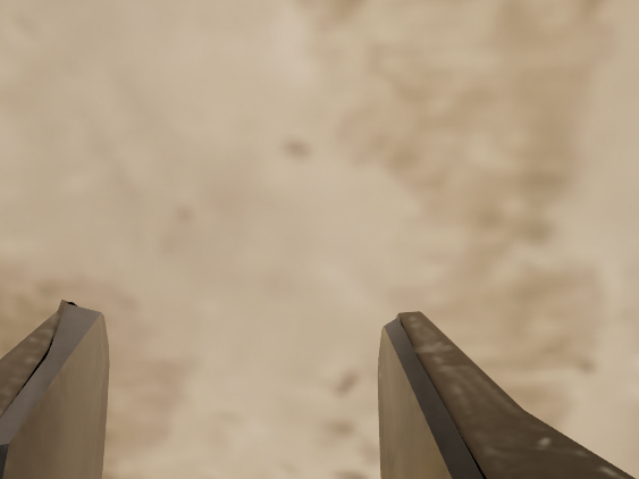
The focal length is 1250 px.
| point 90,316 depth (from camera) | 140 millimeters |
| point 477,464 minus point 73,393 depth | -27 millimeters |
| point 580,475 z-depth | 94 millimeters |
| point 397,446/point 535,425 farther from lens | point 397,446 |
